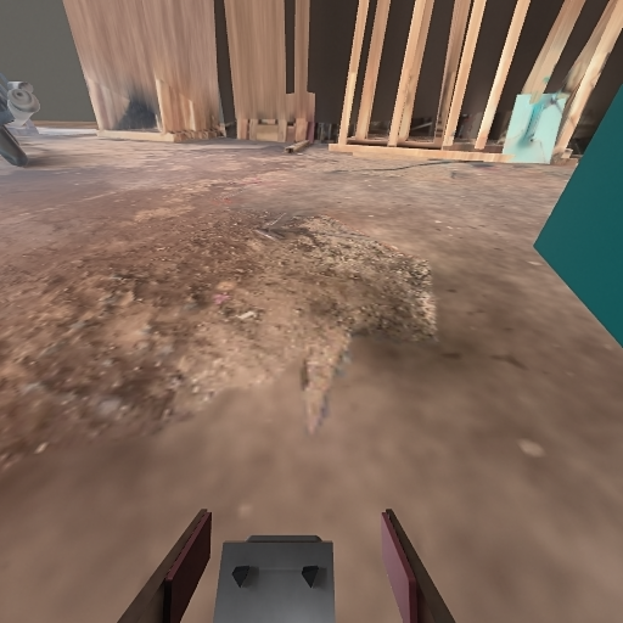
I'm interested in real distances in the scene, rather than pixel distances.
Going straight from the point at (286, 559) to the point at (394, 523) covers 9.7 cm.
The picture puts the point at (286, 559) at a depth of 6.4 cm.
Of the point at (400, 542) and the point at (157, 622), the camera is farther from the point at (400, 542).
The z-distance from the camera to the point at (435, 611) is 9.0 cm.
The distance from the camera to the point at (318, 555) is 6.4 cm.
